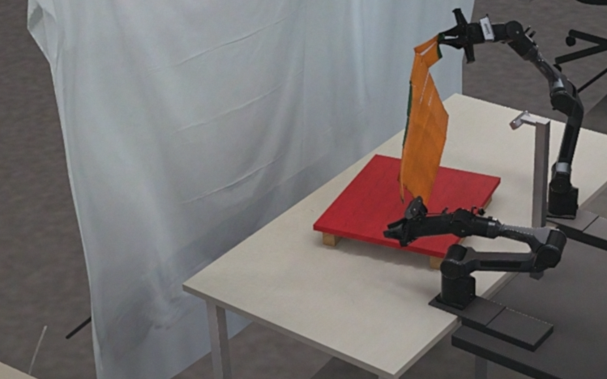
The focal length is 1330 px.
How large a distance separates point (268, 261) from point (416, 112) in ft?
2.132

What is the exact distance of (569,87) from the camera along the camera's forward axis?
12.766ft

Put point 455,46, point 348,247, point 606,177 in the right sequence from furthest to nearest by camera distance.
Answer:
point 606,177
point 348,247
point 455,46

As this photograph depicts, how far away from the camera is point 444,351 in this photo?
4.788 meters

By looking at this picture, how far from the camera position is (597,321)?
3696 mm

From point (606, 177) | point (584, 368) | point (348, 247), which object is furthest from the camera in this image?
point (606, 177)

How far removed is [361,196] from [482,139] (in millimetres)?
656

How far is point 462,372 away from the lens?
4.675 meters

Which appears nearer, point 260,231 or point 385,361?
point 385,361

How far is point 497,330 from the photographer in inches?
143.49

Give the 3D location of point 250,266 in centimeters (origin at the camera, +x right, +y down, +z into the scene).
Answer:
(-15.8, 23.2, 398.9)

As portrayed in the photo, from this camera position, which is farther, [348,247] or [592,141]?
[592,141]

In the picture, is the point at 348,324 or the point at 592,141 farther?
the point at 592,141

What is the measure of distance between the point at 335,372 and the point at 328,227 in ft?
2.907

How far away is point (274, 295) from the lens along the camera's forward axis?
3.851 m

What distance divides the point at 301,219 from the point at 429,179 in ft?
1.485

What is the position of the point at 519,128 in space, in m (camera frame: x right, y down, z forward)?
(0.760, -0.215, 4.660)

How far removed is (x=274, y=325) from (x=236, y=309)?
5.58 inches

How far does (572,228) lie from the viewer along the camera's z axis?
4042 millimetres

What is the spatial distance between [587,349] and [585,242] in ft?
1.726

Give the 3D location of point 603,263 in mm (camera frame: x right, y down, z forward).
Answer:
(890, 220, 3943)

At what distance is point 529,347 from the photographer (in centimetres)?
359.1

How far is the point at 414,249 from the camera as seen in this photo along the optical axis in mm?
3898
